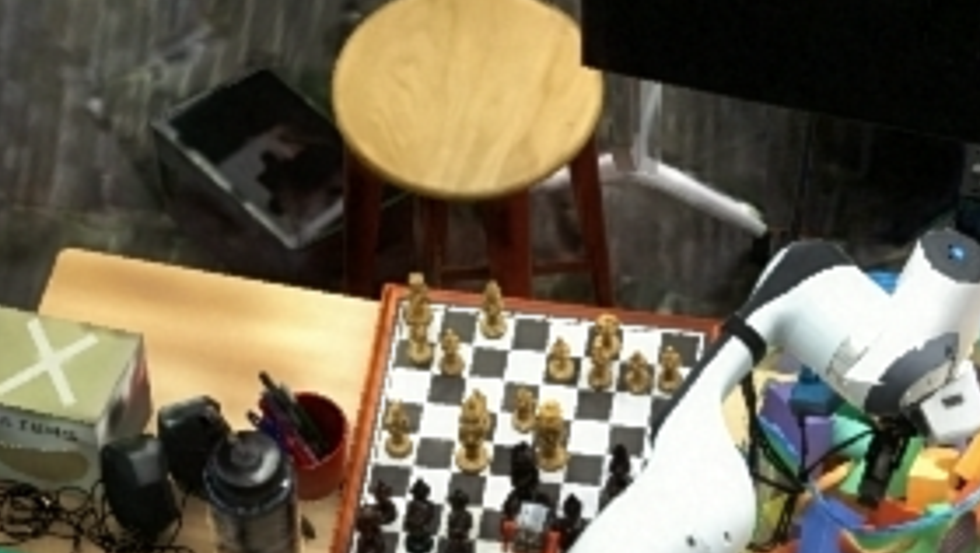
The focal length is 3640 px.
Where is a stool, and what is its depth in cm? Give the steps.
Pixel: (460, 99)
Endpoints: (343, 155), (594, 141)
Span in pixels = √((594 - 343)² + (155 - 141)²) = 251 px
Actual span ≈ 31.5 cm
Depth = focal length · actual span / span in pixels = 3640 · 31.5 / 251 = 456.8 cm
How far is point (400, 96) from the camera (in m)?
4.52
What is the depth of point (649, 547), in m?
3.09
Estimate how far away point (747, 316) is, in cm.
324.3
